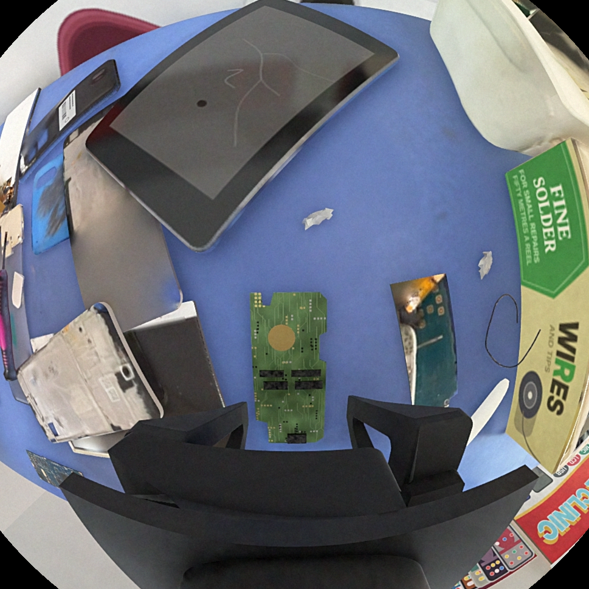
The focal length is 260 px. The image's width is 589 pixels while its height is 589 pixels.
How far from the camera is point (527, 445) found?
12.0 centimetres

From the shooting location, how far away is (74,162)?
0.124 meters

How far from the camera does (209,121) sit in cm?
11.7

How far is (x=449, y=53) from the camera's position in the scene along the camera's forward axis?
0.114 m

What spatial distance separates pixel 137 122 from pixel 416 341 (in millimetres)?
219

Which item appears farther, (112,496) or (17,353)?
(17,353)

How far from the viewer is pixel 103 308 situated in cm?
12.3

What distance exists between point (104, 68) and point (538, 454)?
46.8 centimetres

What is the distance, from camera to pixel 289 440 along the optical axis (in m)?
0.145

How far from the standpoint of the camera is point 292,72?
0.387ft

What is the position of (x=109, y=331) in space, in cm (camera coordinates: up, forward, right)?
(-2.2, 12.3, -10.7)

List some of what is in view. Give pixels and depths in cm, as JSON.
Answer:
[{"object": "black tablet", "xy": [279, 93], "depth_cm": 11.9}, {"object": "teal circuit board", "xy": [437, 340], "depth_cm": 14.3}, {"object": "beige shield plate", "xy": [16, 233], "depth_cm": 12.9}, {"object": "green circuit board", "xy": [282, 345], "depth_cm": 14.2}]

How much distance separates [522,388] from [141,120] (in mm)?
329

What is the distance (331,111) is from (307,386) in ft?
0.520

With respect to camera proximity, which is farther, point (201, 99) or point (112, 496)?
point (201, 99)

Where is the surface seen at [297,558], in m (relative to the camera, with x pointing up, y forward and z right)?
(-0.044, 0.027, 0.001)

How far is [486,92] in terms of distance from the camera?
0.098 meters
